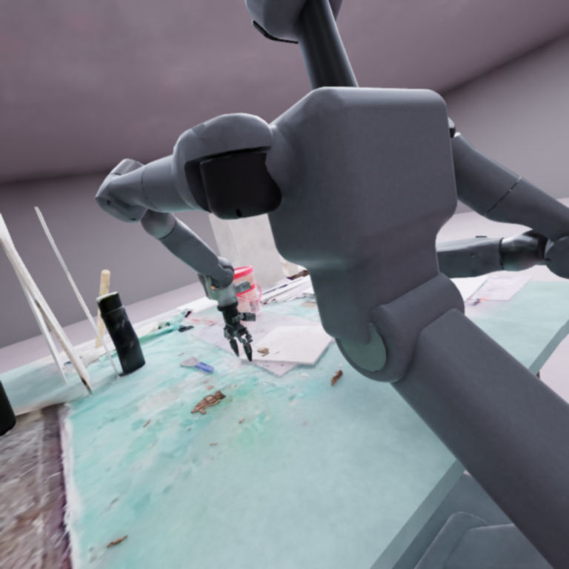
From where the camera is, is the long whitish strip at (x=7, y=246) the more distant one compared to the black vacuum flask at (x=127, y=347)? No
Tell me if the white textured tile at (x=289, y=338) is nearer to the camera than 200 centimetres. Yes
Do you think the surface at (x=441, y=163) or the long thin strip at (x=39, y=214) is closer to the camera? surface at (x=441, y=163)
